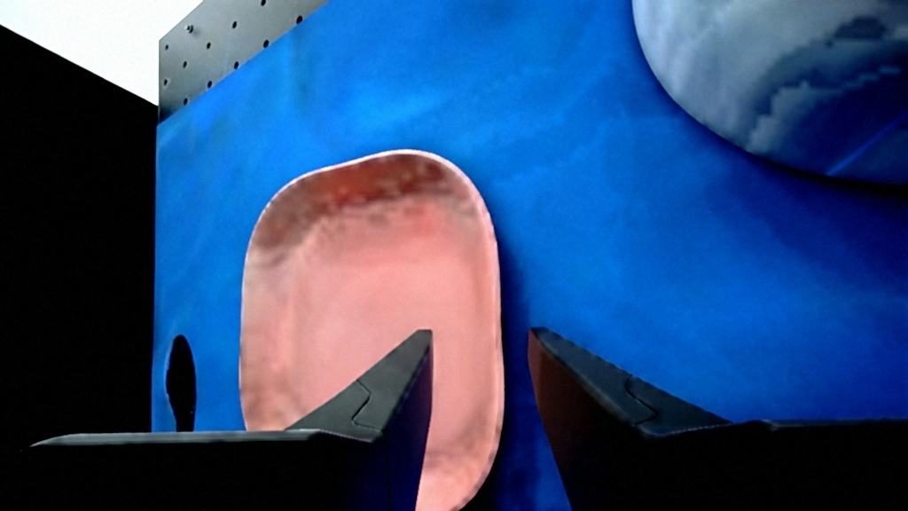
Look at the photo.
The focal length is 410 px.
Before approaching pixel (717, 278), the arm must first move 71 mm to the right and 15 mm up.
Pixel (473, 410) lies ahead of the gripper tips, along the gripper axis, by 29 mm.
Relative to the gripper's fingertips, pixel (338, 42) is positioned 66 mm to the left, 100 mm up and 139 mm forward.
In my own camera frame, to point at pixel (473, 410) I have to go down.
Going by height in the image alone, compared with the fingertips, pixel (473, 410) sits lower.
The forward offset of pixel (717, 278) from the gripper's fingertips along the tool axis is 14 mm.
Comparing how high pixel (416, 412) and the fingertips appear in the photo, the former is lower.
